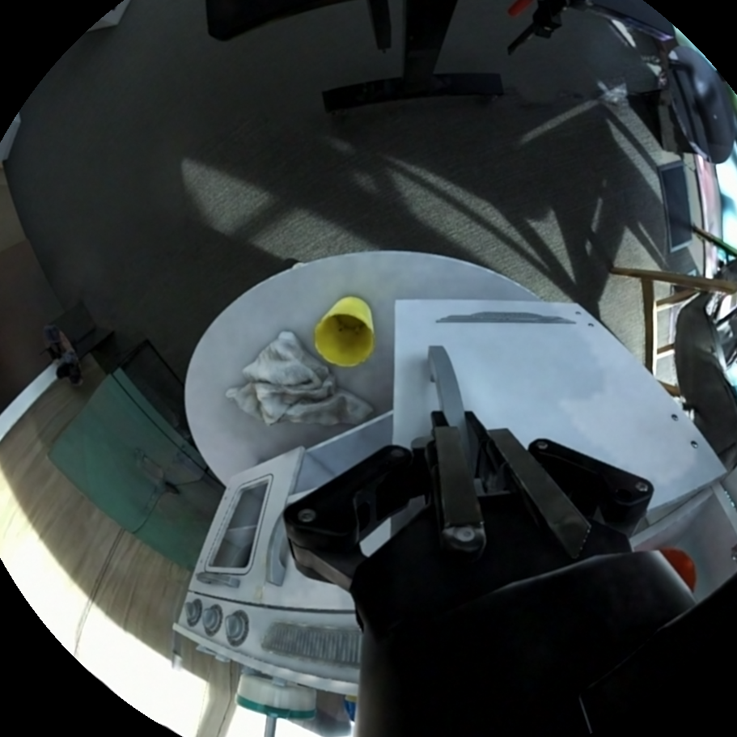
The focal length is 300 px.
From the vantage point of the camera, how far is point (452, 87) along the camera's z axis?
629 mm

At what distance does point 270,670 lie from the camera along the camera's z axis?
199 millimetres

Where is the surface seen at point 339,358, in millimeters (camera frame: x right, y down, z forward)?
(-39, -13, 402)

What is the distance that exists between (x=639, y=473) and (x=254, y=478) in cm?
60.3

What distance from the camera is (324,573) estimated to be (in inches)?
2.93

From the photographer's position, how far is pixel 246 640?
0.827 feet

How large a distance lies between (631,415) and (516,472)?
172mm

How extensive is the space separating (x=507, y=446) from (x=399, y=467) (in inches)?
1.61

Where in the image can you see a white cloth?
(312, 391)

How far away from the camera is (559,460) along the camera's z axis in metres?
0.099

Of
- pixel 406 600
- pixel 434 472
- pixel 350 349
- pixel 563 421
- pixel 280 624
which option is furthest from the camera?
pixel 350 349

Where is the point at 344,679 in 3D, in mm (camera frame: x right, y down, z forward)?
(-27, 285, 169)

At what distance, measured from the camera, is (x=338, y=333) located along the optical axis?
435 millimetres

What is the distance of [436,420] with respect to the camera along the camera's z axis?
148mm

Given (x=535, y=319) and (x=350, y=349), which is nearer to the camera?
(x=535, y=319)

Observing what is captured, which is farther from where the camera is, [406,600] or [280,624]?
[280,624]

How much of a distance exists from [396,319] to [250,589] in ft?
1.353

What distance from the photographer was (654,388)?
181 mm
